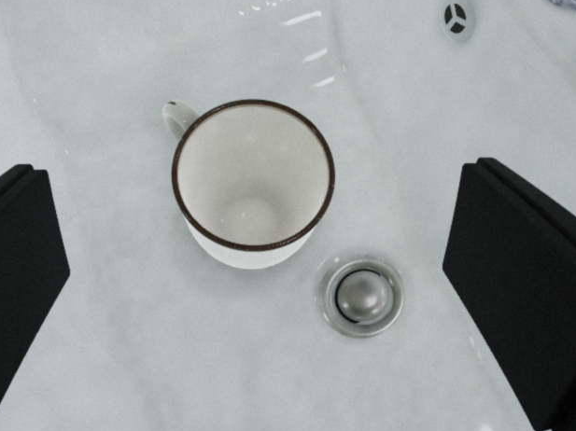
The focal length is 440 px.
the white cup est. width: 0.08 meters.
